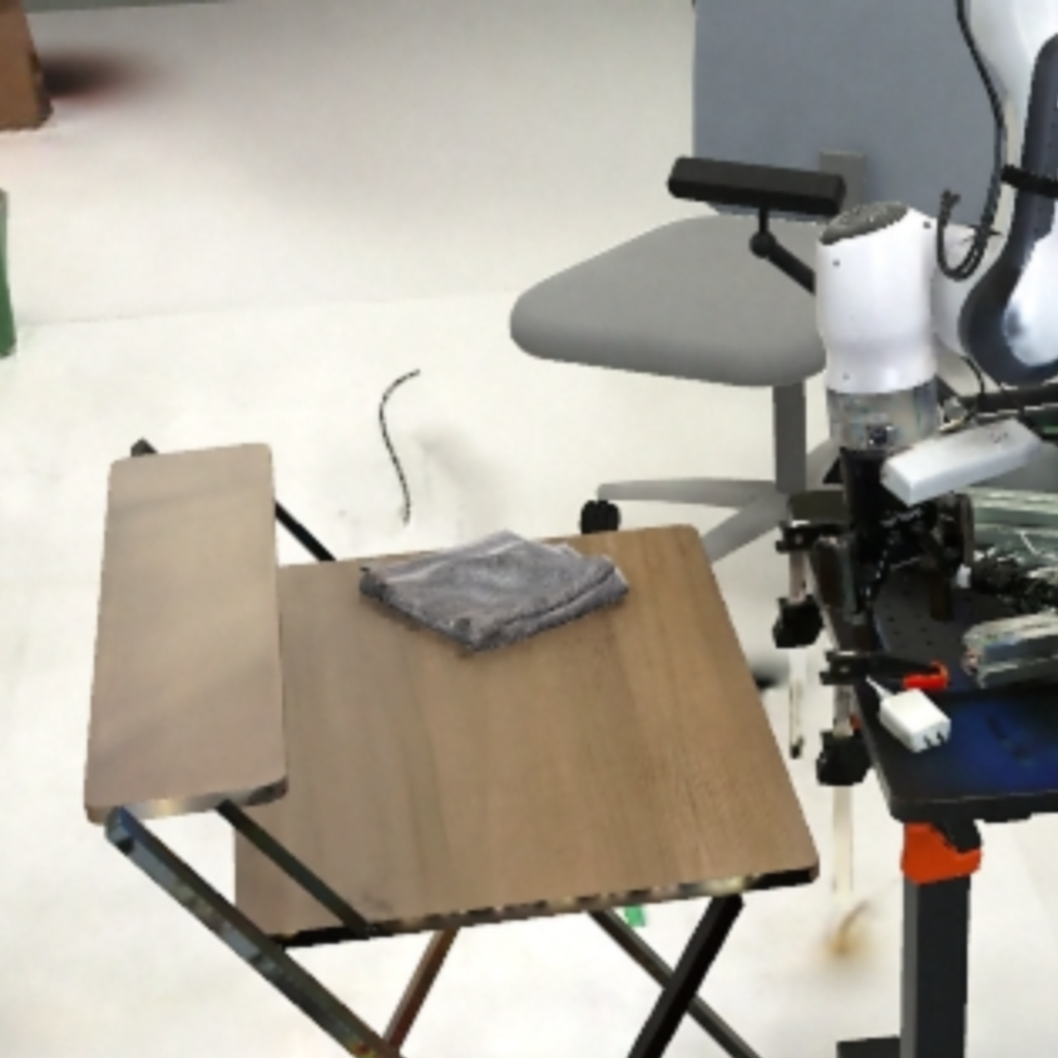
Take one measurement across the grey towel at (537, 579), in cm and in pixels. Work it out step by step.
Actual size: about 19.6 cm
Edge pixels: (403, 612), (613, 561)
Size in the image = sqrt((613 - 403)^2 + (612 - 561)^2) = 216 px
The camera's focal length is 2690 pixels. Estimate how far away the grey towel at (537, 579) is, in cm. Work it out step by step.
Distance from the camera = focal length * actual size / size in the image = 2690 * 19.6 / 216 = 244.1 cm
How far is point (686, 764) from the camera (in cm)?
221.3
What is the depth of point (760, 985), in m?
3.145
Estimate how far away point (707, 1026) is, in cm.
289.6
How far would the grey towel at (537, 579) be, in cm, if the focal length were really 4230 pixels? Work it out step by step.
Distance from the camera = focal length * actual size / size in the image = 4230 * 19.6 / 216 = 383.8 cm
